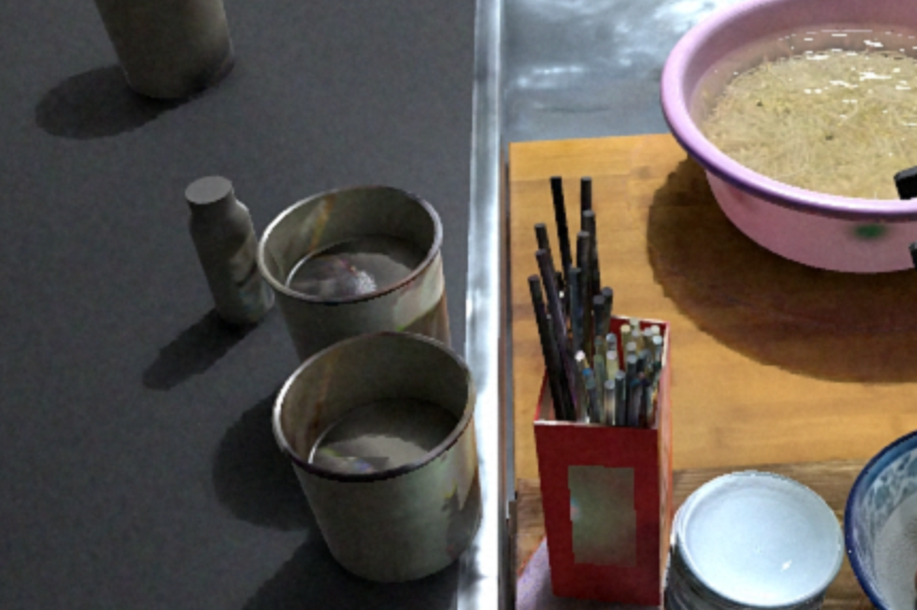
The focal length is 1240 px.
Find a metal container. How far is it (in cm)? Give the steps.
Pixel: (390, 436)
Endpoints: (341, 340), (450, 563)
Size in pixels = √((450 − 341)² + (563 − 340)²) = 248 px
Physical size ≈ 16.1 cm
Depth = focal length × physical size / size in pixels = 1240 × 16.1 / 248 = 80.5 cm
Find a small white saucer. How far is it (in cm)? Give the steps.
Pixel: (758, 540)
Endpoints: (677, 540), (844, 540)
Size in pixels = 844 − 677 = 167 px
Physical size ≈ 9.7 cm
Depth = focal length × physical size / size in pixels = 1240 × 9.7 / 167 = 72.0 cm
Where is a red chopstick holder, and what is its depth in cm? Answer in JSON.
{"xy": [630, 485], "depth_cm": 72.7}
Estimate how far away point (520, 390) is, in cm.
96.5
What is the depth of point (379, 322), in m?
0.85
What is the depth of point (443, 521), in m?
0.78
